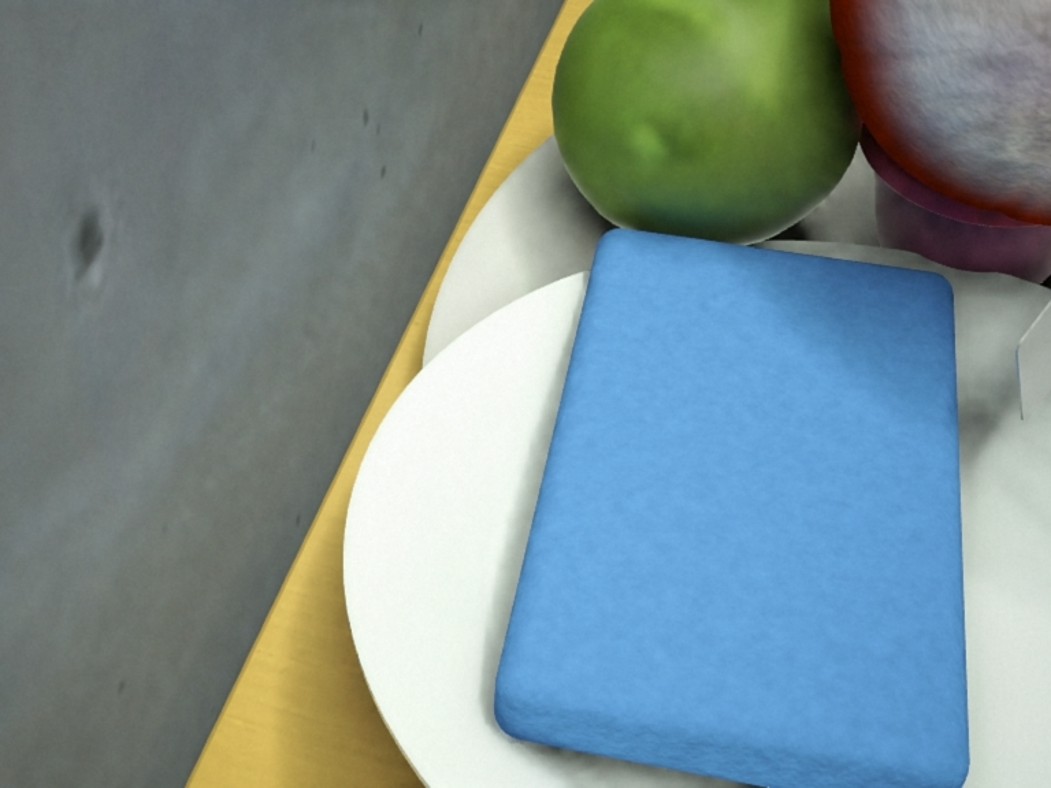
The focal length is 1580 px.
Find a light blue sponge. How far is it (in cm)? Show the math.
Pixel: (819, 561)
Edges: (540, 486), (961, 545)
Apparent span = √((961 - 540)² + (545 - 486)²) = 425 px
Actual span ≈ 7.1 cm
Depth = focal length × actual span / apparent span = 1580 × 7.1 / 425 = 26.4 cm
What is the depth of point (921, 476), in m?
0.276
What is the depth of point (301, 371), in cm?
31.4
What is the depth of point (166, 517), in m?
0.270
